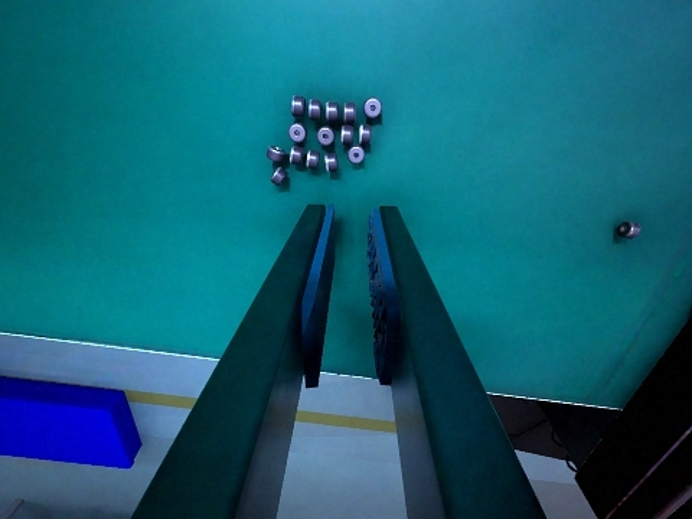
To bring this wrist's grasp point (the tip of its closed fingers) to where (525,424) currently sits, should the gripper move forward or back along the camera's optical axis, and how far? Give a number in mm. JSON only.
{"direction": "forward", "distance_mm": 698}

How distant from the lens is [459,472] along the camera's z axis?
0.026m

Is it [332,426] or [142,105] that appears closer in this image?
[142,105]

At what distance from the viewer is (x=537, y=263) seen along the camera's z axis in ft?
0.363

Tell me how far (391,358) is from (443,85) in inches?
3.07

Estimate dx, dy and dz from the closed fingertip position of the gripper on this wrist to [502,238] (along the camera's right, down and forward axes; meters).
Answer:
(0.055, 0.001, 0.009)

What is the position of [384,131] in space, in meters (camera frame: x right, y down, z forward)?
(0.012, -0.040, 0.091)

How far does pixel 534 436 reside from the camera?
81.8cm

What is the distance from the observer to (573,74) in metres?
0.083

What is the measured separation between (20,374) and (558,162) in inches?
73.64

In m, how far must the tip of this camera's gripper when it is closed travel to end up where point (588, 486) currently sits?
0.202

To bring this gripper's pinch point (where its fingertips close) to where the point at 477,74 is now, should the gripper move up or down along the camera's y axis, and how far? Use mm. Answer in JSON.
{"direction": "up", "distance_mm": 44}

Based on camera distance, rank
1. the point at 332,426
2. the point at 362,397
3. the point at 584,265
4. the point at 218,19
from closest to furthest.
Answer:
the point at 218,19 < the point at 584,265 < the point at 362,397 < the point at 332,426

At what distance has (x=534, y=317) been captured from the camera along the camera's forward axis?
12.3cm

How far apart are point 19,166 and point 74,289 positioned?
1.98 inches

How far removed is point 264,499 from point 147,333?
0.131m

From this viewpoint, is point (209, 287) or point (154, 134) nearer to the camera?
point (154, 134)

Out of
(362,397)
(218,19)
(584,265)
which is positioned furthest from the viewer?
(362,397)

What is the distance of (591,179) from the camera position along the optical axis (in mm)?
96

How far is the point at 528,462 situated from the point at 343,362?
5.813 ft

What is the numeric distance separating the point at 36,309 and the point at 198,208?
9.6 cm

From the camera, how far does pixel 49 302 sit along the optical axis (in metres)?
0.127

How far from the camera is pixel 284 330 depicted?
0.041 m

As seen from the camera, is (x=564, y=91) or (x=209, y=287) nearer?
(x=564, y=91)

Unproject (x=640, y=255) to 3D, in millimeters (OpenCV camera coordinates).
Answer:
(108, -1, 108)

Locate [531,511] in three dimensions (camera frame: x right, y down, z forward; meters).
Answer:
(0.015, 0.020, 0.023)

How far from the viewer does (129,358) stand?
45.00 inches
